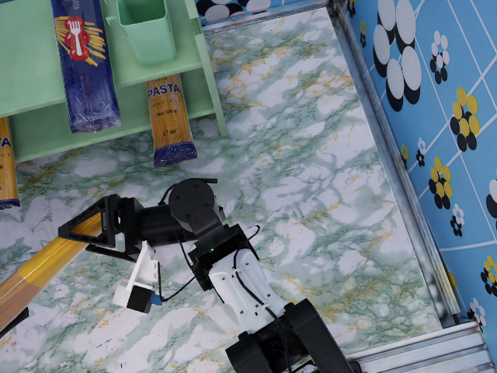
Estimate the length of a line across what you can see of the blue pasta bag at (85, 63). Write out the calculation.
Physical size ≈ 7.0 cm
Endpoints: (60, 68), (110, 60)
Size in pixels = sqrt((110 - 60)^2 + (68 - 60)^2) = 51 px
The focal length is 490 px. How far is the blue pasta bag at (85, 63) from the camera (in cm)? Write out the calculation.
Distance = focal length * physical size / size in pixels = 490 * 7.0 / 51 = 67.3 cm
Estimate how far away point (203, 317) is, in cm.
86.8
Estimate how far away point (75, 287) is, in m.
0.896
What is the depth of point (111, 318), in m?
0.874
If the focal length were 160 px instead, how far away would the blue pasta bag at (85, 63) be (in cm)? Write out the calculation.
Distance = focal length * physical size / size in pixels = 160 * 7.0 / 51 = 22.0 cm
